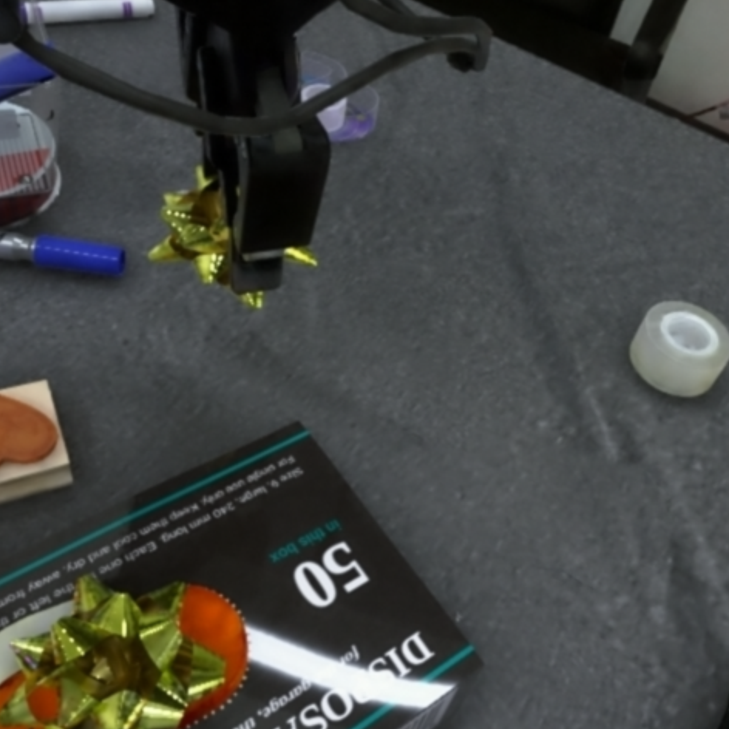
Estimate depth: the wooden stamp seen at x=22, y=425. Write numbers in words.
Answer: four hundred twelve millimetres
Where along the depth axis is the point at x=700, y=488, counting from the camera? Write numbers in words.
Answer: four hundred sixty-seven millimetres
As seen in the photo, which lies farther from the camera: the gold bow seen at x=206, y=255 or the point at x=220, y=325?
Answer: the point at x=220, y=325
What's the camera's distance to the point at x=536, y=349? Write numbers in words.
Answer: five hundred nineteen millimetres
Tell me the distance from the viewpoint to the point at x=430, y=10. Write numbers in words.
Answer: seven hundred sixty-eight millimetres
How much distance separates the camera from the point at x=722, y=243? Write numbers in words.
Answer: six hundred nine millimetres
